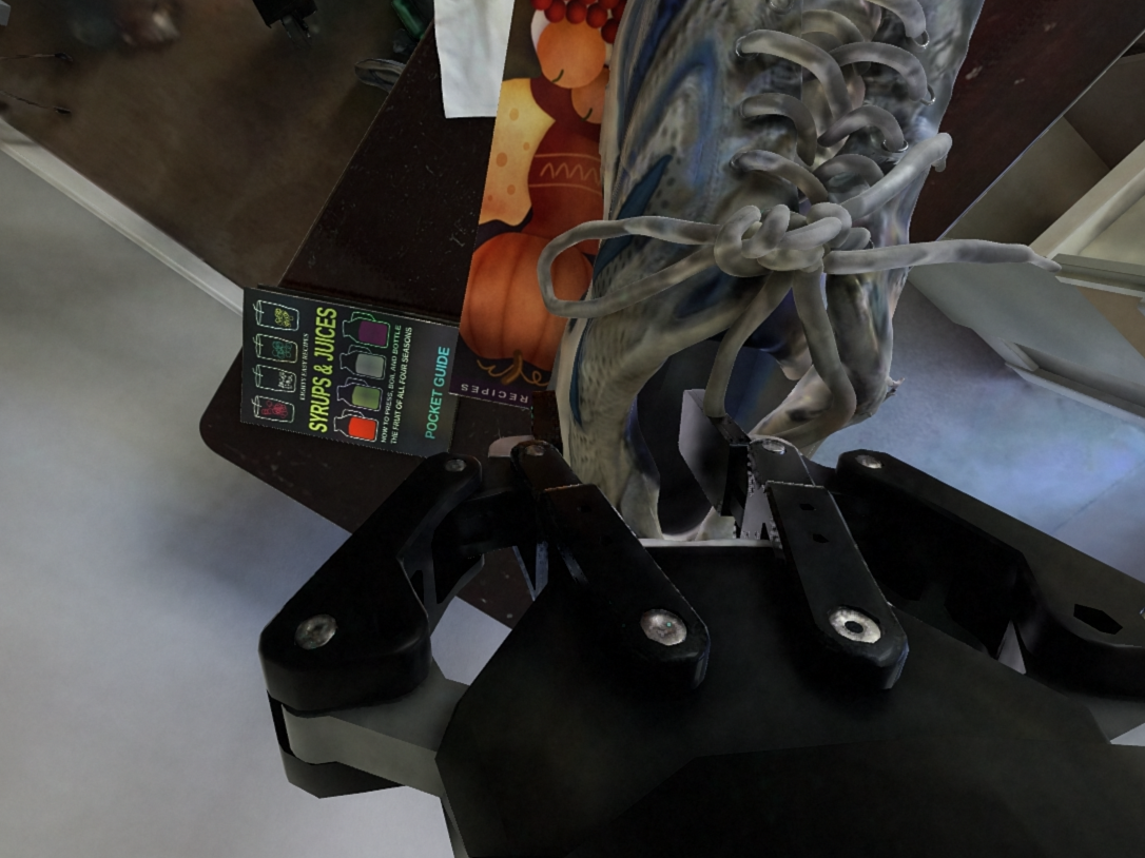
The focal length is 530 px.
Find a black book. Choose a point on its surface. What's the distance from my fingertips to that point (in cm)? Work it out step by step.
Where the fingertips would meet: pixel (617, 417), depth ≈ 17.1 cm
Black book: pixel (327, 390), depth ≈ 53.4 cm
Ahead = object depth − fingertip depth = 53.4 − 17.1 = 36.3 cm
Right of the fingertips ≈ -22.5 cm
Down from the fingertips ≈ 1.1 cm
Straight-line distance = √(ahead² + right² + down²) = √(36.3² + (-22.5)² + 1.1²) = 42.7 cm
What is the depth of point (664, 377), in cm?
21.4
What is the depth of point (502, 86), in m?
0.212
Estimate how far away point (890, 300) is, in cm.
14.7
